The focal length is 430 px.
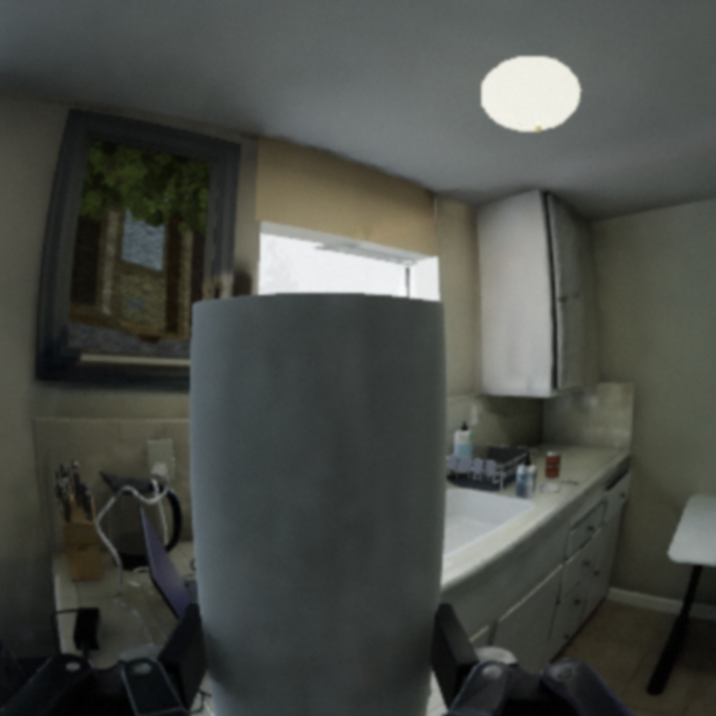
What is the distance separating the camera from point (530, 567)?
4.053 ft

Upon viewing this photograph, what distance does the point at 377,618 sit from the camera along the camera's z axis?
0.10 metres

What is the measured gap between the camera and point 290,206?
1331 mm

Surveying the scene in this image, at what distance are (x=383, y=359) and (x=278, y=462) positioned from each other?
34mm

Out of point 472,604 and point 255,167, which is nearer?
point 472,604

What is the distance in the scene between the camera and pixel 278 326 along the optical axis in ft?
0.32

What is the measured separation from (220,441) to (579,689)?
111mm

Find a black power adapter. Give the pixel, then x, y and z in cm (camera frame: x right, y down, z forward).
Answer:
(86, 629), at (-47.9, 51.4, 56.9)

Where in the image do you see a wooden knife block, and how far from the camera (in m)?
(78, 528), 0.774 m

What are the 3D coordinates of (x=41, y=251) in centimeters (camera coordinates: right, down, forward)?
(-81.3, -25.8, 87.2)

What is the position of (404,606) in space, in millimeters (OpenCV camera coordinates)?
(14, 70, 107)

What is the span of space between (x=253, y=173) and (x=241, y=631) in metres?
1.35

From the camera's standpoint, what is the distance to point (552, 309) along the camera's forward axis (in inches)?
68.42

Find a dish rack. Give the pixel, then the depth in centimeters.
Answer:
(491, 468), 158.5 centimeters

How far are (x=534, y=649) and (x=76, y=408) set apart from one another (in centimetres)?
178.9

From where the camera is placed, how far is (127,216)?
1.01 m

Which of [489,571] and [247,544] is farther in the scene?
[489,571]

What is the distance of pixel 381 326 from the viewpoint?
10.2 centimetres

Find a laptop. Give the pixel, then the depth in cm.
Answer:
[191,588], 81.2 cm

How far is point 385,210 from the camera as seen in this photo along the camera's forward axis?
1.60 meters

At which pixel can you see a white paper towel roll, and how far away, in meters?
[280, 439], 0.097 meters

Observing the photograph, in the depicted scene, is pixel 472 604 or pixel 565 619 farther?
pixel 565 619
